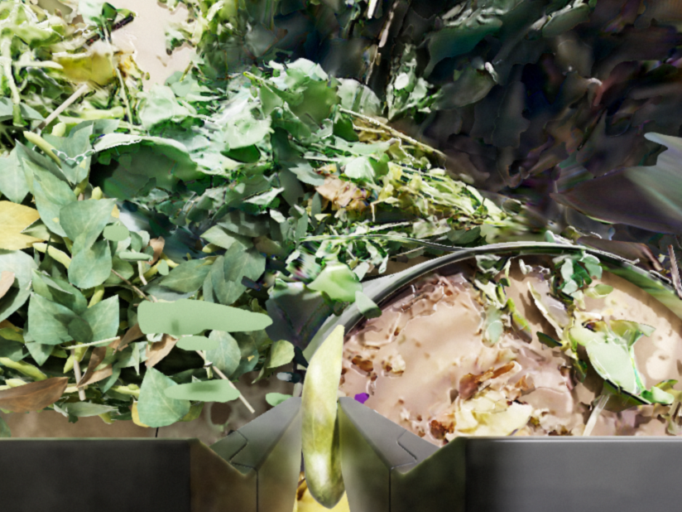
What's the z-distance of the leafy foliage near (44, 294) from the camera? 241 mm
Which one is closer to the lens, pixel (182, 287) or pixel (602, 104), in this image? Pixel (182, 287)
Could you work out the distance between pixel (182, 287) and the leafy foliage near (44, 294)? 116 mm
